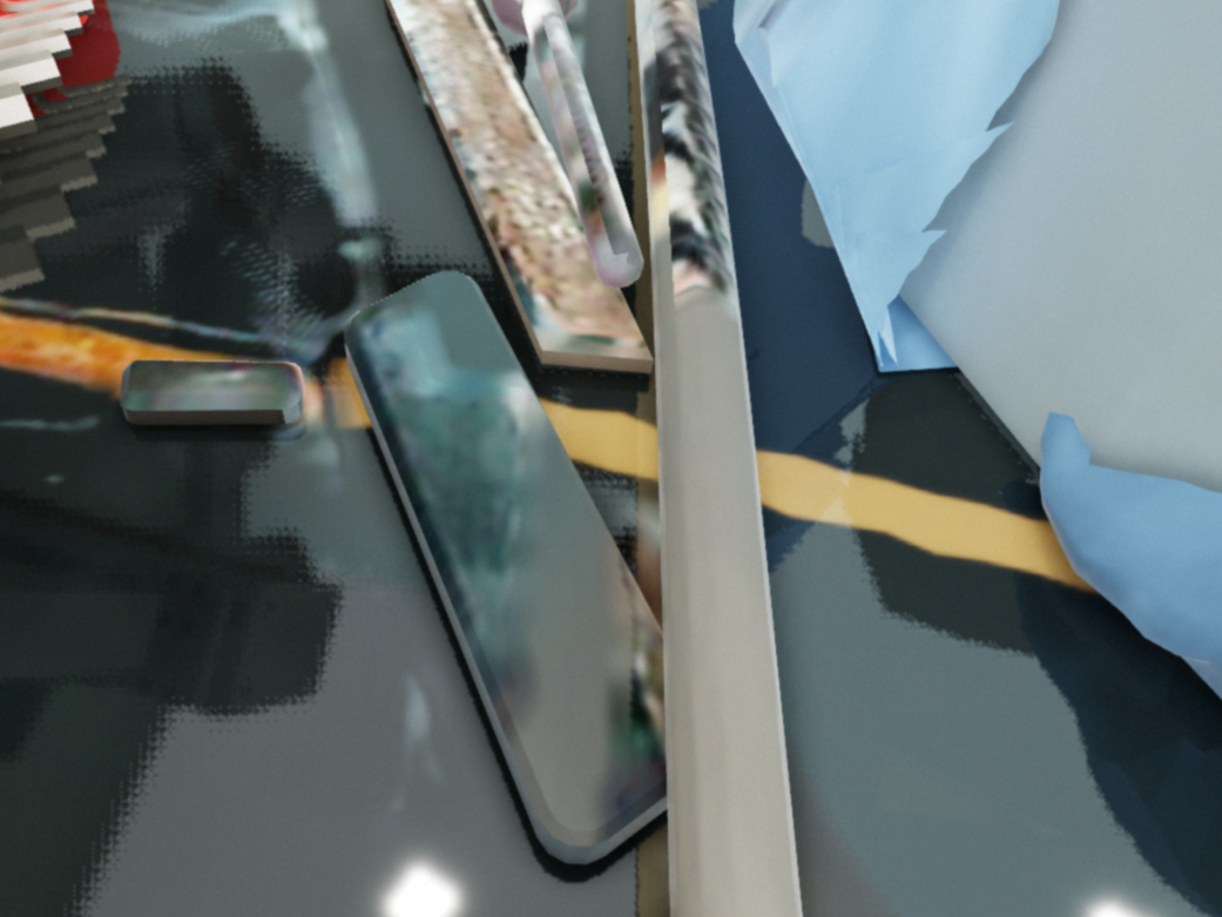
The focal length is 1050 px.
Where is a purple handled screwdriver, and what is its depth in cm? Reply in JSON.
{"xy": [558, 56], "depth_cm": 22.8}
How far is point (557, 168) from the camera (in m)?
0.225
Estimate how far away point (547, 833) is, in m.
0.139
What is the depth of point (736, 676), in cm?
13.3
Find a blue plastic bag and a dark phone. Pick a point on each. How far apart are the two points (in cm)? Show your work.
Blue plastic bag: pixel (864, 106), depth ≈ 15.4 cm
Dark phone: pixel (574, 763), depth ≈ 14.2 cm
Gap across the image ≈ 10.3 cm
Depth gap = 15.4 - 14.2 = 1.2 cm
Distance = √(gap across the image² + depth gap²) = √(10.3² + 1.2²) = 10.4 cm
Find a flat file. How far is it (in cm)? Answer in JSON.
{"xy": [542, 231], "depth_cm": 21.2}
